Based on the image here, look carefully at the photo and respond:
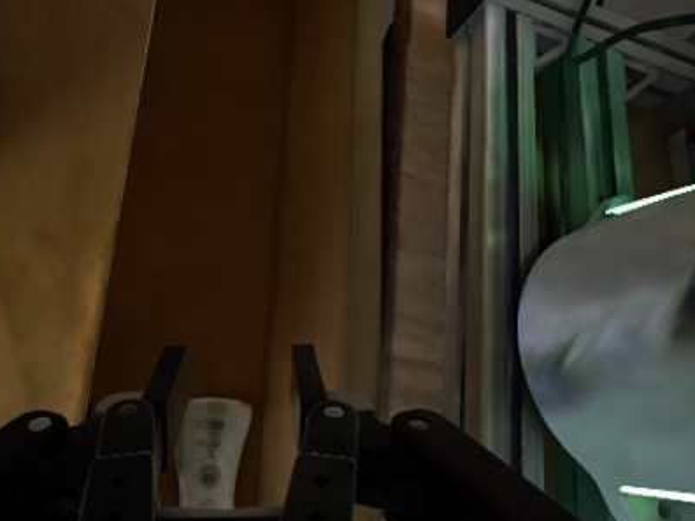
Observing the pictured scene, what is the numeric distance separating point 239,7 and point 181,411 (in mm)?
525

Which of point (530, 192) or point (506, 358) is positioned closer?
point (506, 358)

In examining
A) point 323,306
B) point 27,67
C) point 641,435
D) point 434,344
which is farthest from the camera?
point 323,306

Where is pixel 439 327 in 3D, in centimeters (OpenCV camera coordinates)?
(5.3, 4.1, 32.2)

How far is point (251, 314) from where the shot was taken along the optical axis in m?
0.460

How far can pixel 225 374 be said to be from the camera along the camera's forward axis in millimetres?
434

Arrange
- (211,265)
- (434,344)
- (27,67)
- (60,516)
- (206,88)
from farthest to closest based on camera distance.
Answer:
1. (206,88)
2. (211,265)
3. (434,344)
4. (27,67)
5. (60,516)

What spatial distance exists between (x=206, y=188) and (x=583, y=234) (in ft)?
1.044

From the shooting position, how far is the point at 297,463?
95mm

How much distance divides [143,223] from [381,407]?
27.6 cm

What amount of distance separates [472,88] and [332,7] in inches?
6.48

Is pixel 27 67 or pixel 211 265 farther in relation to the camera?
pixel 211 265

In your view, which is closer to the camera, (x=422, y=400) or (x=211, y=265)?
(x=422, y=400)

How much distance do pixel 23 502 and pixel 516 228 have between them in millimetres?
281

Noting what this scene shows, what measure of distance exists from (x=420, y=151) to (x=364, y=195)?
0.167 ft

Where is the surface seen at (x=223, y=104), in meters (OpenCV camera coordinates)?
(-0.128, -0.159, 0.512)

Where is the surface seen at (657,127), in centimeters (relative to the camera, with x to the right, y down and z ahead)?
(24.6, -10.7, 46.8)

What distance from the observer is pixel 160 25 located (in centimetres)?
50.7

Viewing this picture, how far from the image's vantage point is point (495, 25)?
364mm

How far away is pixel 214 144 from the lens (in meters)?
0.494

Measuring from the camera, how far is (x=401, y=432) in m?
0.114

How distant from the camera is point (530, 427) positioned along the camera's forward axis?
28.1cm

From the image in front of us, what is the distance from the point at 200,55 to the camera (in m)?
0.517
